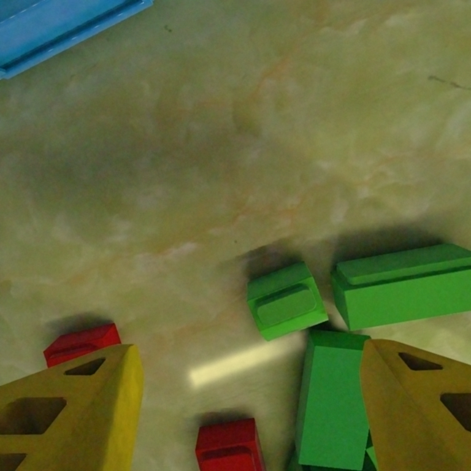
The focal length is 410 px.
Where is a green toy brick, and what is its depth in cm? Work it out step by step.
Pixel: (269, 300)
Edges: (252, 314), (317, 289)
Size in the image = √((317 − 252)² + (314 − 289)²) = 70 px
True size ≈ 3.2 cm
Distance = focal length × true size ÷ size in the image = 410 × 3.2 ÷ 70 = 18.7 cm
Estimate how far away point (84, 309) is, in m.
0.221
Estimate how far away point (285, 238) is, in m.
0.210
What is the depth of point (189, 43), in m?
0.195
